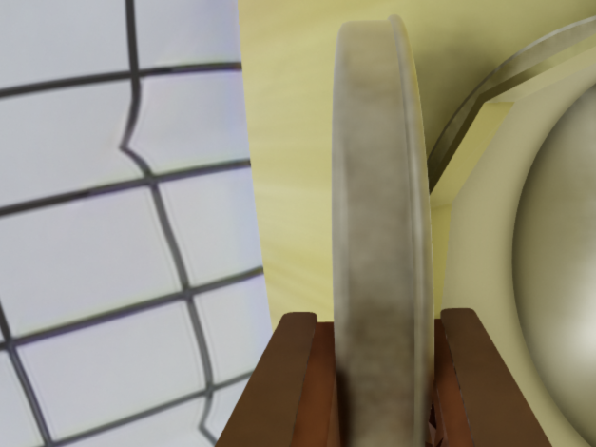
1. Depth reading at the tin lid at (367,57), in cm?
Approximately 6.1cm.
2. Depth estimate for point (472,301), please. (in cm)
Approximately 10.4cm.
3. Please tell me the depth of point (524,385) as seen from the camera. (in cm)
Approximately 10.5cm.
